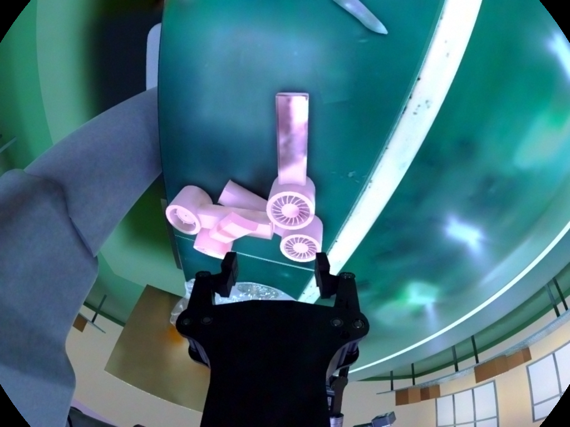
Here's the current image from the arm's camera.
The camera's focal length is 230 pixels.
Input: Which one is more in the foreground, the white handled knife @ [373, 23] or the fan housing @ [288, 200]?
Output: the white handled knife
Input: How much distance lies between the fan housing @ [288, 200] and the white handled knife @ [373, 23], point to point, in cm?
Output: approximately 22.8 cm
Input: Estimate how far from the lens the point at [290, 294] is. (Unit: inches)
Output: approximately 20.6 in
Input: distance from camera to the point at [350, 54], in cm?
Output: approximately 19.1 cm
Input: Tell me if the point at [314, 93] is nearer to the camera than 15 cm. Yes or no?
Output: no
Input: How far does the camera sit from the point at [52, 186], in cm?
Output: approximately 15.1 cm
